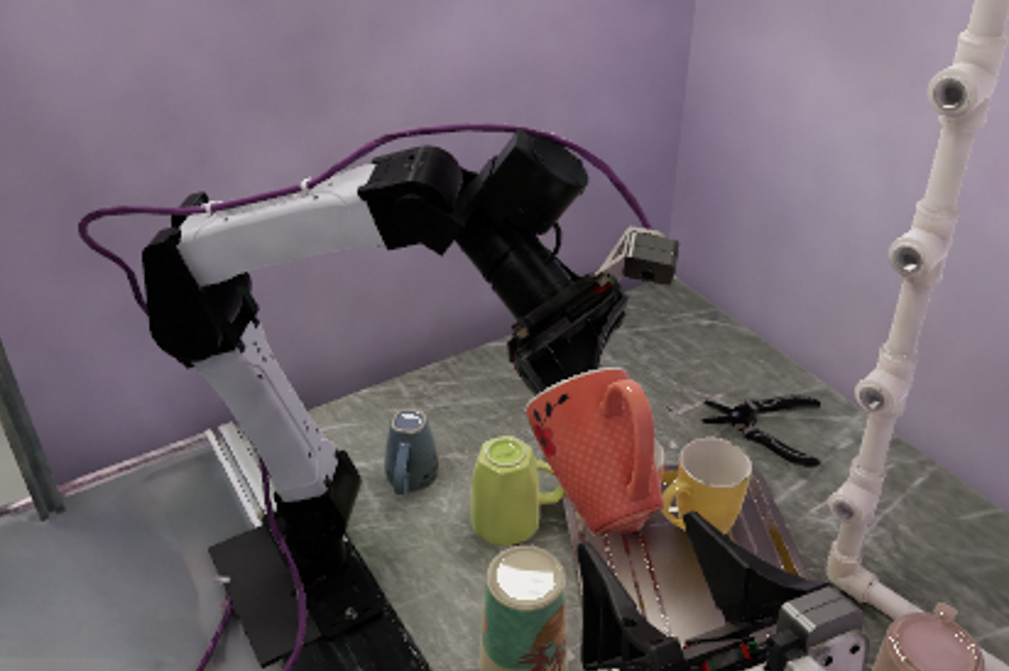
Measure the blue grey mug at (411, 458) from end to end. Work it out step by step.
True span ≈ 10.4 cm
Opposite edges: (411, 408), (411, 491)
Apparent span = 491 − 408 = 83 px
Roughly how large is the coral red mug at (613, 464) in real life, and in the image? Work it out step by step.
True span ≈ 11.1 cm
Opposite edges: (570, 377), (642, 521)
Apparent span = √((642 − 570)² + (521 − 377)²) = 161 px
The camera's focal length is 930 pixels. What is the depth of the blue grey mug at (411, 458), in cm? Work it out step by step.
Distance from the camera = focal length × true span ÷ apparent span = 930 × 10.4 ÷ 83 = 116.5 cm
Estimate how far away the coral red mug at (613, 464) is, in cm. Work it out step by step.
Distance from the camera = focal length × true span ÷ apparent span = 930 × 11.1 ÷ 161 = 64.1 cm
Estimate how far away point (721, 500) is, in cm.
104.8
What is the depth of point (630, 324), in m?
1.467
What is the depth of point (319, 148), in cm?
118.5
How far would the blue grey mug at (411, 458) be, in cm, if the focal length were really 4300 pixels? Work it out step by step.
Distance from the camera = focal length × true span ÷ apparent span = 4300 × 10.4 ÷ 83 = 538.8 cm
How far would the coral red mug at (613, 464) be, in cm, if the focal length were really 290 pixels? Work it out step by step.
Distance from the camera = focal length × true span ÷ apparent span = 290 × 11.1 ÷ 161 = 20.0 cm
